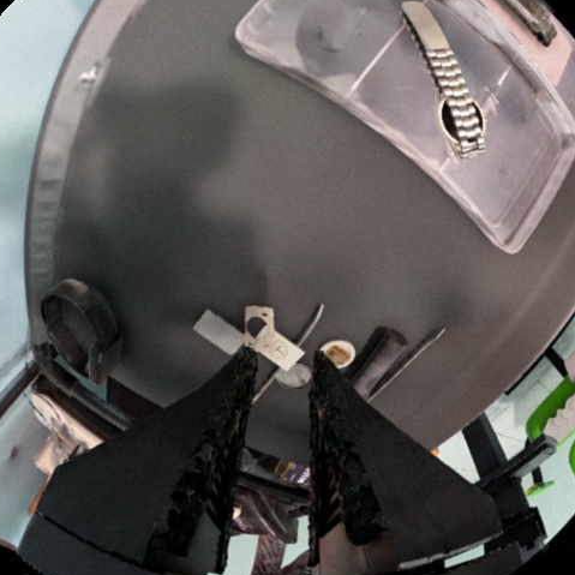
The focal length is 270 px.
Please tell me whether the round wristwatch located at column 430, row 41 or the beige plate located at column 259, row 347 is farther from the camera.
the beige plate
Please tell me whether the surface at column 279, row 258 or the blue-grey rectangular plate located at column 228, row 339 is farther from the camera.
the blue-grey rectangular plate located at column 228, row 339
Distance between the surface at column 457, row 277 and the blue-grey rectangular plate located at column 228, row 339 please
In m, please.
0.139 m
Determine whether the surface at column 120, row 102 is positioned farther from the camera than the smartwatch located at column 95, row 311.
no
